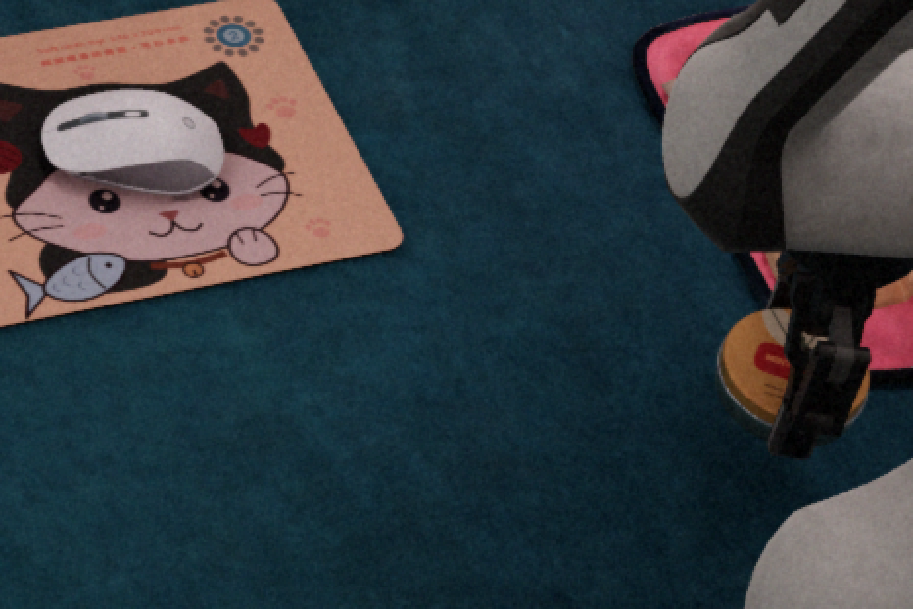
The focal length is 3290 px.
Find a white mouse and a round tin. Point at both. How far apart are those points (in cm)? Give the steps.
White mouse: at (144, 157), depth ≈ 175.2 cm
Round tin: at (729, 408), depth ≈ 164.5 cm
Offset in the image plane ≈ 32.4 cm
Depth offset = 175.2 − 164.5 = 10.7 cm
Distance = √(offset in the image plane² + depth offset²) = √(32.4² + 10.7²) = 34.1 cm
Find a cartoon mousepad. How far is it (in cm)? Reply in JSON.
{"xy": [257, 93], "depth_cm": 183.4}
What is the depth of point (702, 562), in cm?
165.3
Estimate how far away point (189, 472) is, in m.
1.644
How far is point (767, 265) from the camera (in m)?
1.795
